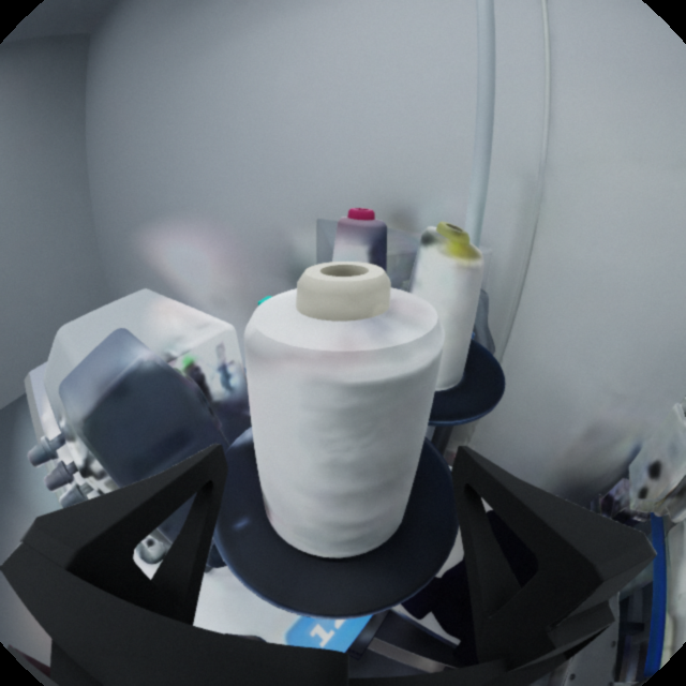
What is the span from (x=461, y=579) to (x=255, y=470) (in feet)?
2.28

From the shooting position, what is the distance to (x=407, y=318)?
8.4cm

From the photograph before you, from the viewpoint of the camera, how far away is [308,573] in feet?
0.39

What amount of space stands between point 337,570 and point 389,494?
0.200 feet

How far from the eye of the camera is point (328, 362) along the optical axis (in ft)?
0.23

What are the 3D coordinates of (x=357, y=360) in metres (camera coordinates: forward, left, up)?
(0.071, -0.003, -0.004)

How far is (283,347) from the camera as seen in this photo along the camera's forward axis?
0.245 ft

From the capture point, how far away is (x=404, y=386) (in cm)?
7.6

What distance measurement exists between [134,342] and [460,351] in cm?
25.9

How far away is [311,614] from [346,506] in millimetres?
67

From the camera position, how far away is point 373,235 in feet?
1.02

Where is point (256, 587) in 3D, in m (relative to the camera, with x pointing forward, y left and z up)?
(0.111, 0.040, -0.114)

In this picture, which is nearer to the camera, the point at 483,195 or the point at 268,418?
the point at 268,418

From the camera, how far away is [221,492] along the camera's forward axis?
0.10 m

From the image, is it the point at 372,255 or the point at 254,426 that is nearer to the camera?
the point at 254,426

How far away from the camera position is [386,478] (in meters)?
0.10

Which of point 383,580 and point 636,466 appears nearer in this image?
point 383,580
